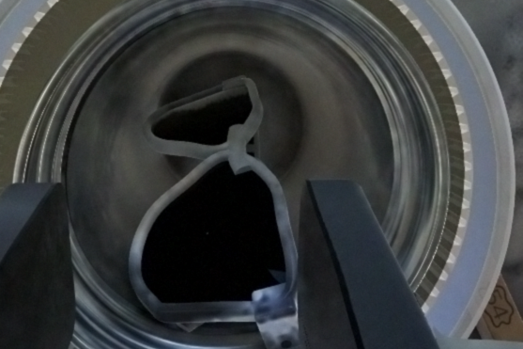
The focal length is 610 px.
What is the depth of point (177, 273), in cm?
15.7
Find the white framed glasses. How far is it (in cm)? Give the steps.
Pixel: (220, 191)
Edges: (142, 217), (288, 213)
Apparent span = √((288 - 142)² + (217 - 213)²) = 146 px
Actual span ≈ 4.2 cm
Distance = focal length × actual span / apparent span = 610 × 4.2 / 146 = 17.5 cm
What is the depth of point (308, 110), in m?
0.244
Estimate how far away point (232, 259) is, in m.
0.155
